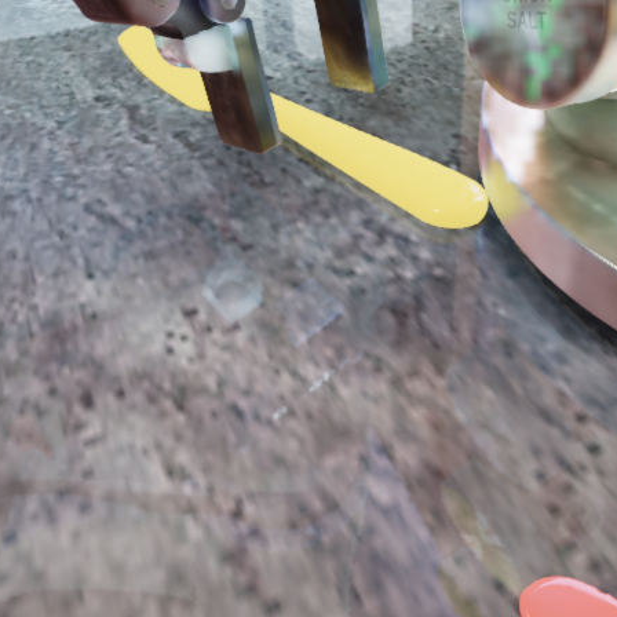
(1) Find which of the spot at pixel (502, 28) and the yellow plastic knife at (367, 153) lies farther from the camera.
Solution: the yellow plastic knife at (367, 153)
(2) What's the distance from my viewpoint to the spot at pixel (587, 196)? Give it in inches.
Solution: 7.4 in
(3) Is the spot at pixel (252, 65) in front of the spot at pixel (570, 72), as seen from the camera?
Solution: no
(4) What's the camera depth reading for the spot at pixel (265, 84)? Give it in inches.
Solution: 8.7 in
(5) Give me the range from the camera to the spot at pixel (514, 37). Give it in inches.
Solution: 6.6 in
